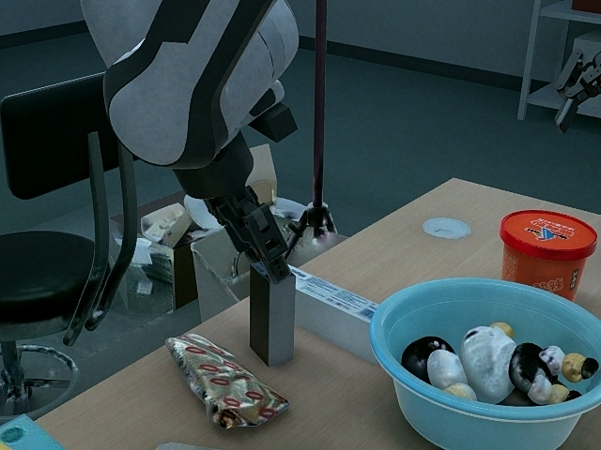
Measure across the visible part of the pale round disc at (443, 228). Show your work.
Real size ≈ 7.3 cm
Edges: (422, 228), (470, 228)
Apparent size = 470 − 422 = 48 px
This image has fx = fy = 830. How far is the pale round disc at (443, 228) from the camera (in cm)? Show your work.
Distance from the camera = focal length × real size ÷ apparent size = 830 × 7.3 ÷ 48 = 126.2 cm
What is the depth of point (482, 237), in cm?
122.9
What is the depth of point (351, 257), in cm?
115.9
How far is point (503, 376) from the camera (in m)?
0.794
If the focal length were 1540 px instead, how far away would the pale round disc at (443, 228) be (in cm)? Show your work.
Distance from the camera = focal length × real size ÷ apparent size = 1540 × 7.3 ÷ 48 = 234.2 cm
